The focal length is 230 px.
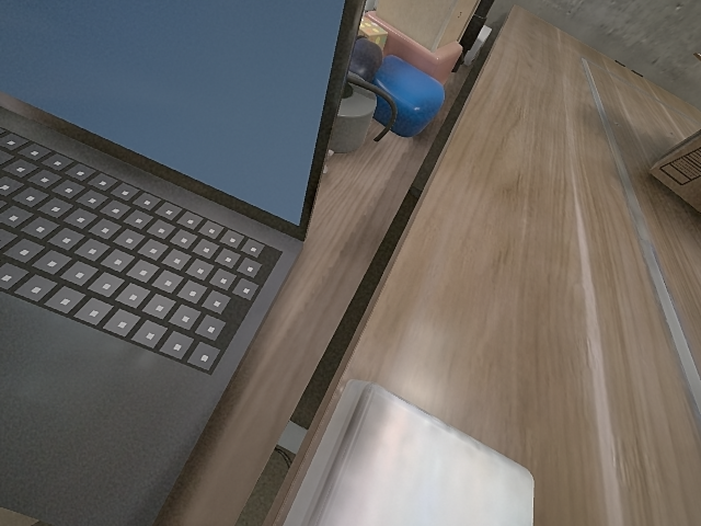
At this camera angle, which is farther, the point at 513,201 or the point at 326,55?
the point at 513,201

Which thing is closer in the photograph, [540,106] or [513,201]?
[513,201]

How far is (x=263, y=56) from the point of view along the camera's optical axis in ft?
0.445

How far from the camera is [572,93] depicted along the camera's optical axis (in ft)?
1.593

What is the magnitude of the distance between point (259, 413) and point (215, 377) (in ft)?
0.147

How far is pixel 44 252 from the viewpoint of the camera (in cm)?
17.5

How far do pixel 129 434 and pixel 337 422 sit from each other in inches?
5.78

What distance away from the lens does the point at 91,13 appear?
0.144 m

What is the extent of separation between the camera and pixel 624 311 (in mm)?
211

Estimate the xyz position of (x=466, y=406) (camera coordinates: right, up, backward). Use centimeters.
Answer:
(6.8, -8.5, -13.5)

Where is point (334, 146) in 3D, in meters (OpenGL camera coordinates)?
(-0.022, 0.164, -0.322)

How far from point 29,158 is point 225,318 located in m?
0.231

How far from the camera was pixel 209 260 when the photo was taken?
204 millimetres

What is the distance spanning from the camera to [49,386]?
144 millimetres

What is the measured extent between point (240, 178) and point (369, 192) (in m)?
0.173

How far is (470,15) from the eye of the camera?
1.420 feet

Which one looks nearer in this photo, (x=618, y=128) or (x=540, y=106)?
(x=540, y=106)
